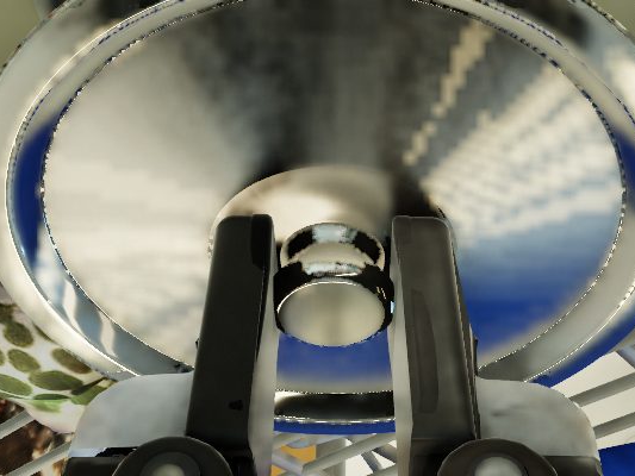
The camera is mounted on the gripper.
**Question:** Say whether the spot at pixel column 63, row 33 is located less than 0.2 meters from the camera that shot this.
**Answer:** Yes.

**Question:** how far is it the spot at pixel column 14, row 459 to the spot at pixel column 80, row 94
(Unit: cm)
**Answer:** Roughly 91.4 centimeters.

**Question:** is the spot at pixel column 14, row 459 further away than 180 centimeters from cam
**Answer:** No.

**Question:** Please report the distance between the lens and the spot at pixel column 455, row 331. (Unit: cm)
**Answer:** Roughly 9.6 centimeters.

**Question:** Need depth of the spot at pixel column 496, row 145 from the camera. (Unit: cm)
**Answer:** Roughly 10.7 centimeters.

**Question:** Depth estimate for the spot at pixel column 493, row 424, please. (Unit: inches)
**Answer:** Roughly 3.5 inches.

